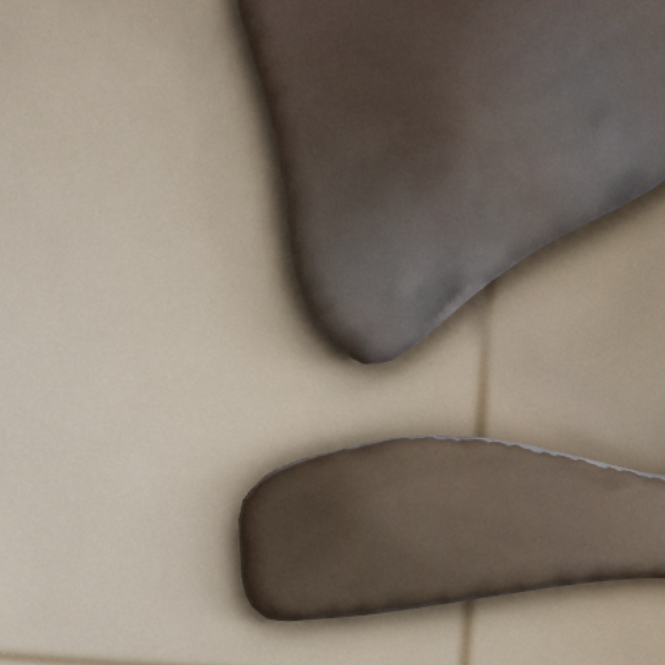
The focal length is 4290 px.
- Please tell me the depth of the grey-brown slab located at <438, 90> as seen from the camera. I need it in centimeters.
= 117.8
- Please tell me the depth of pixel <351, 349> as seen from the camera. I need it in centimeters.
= 117.9
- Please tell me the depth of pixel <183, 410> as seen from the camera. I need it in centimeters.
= 118.4
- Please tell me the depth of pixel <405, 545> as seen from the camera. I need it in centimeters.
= 116.1
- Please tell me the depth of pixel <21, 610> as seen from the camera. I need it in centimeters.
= 117.0
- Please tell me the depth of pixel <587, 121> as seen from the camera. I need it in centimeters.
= 118.0
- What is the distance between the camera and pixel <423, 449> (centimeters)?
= 116.9
